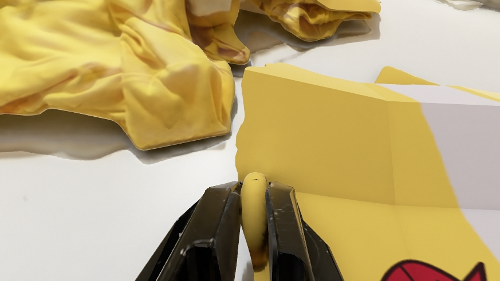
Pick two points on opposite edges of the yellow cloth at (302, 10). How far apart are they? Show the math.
Physical size ~ 14.9 cm
Edge pixels: (244, 10), (380, 10)
Size in the image = 380 - 244 = 136 px
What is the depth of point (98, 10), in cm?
16.6
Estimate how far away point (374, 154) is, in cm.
11.6
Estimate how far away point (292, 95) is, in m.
0.115
